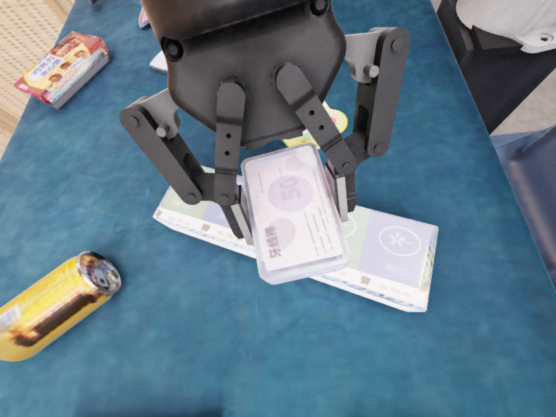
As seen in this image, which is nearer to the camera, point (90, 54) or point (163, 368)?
point (163, 368)

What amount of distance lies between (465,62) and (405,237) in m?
0.324

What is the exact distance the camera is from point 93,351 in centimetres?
26.9

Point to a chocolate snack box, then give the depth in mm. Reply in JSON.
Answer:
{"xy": [58, 66], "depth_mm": 409}

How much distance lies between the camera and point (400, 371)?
0.751ft

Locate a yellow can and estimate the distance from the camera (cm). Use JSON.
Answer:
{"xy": [70, 299], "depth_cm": 24.0}

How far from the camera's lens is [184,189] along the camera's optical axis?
14.1cm

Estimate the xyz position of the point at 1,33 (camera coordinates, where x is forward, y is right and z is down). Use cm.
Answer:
(91.3, -103.4, -65.2)

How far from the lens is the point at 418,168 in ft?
0.986

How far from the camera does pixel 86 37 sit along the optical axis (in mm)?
429

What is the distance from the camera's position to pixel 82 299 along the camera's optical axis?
0.244 m

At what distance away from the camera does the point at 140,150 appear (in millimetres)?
369

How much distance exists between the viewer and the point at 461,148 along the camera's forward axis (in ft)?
0.996

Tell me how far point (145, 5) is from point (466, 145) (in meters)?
0.345

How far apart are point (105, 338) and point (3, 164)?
355 mm

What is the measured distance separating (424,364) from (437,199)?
0.166 m

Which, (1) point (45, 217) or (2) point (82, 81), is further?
(2) point (82, 81)

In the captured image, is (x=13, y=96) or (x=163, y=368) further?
(x=13, y=96)

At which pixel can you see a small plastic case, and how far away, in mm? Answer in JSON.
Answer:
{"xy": [278, 181], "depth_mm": 176}

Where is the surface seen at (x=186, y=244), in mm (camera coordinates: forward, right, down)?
(302, -111, 43)
